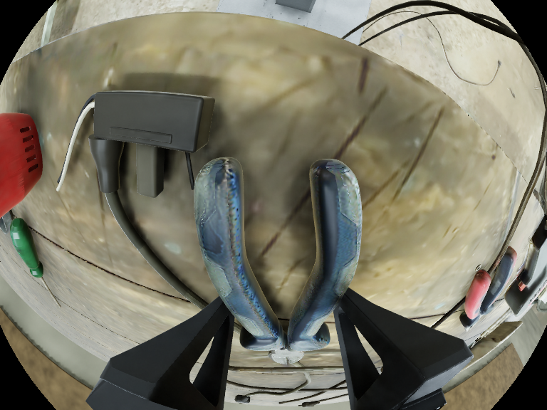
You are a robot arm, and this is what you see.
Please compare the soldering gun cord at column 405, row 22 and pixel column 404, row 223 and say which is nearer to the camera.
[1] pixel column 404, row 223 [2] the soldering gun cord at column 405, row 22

[1] pixel column 404, row 223

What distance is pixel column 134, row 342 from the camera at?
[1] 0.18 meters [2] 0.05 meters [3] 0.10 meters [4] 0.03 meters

[1] 0.18 meters

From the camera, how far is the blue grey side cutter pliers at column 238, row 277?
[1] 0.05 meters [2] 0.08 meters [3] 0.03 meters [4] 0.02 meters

[2] 0.08 meters

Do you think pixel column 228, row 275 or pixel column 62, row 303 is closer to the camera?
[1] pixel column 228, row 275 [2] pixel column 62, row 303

[1] pixel column 228, row 275

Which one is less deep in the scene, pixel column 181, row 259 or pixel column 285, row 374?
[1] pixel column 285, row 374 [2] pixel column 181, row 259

[2] pixel column 181, row 259

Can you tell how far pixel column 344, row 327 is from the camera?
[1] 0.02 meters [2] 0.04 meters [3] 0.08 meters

[3] 0.08 meters

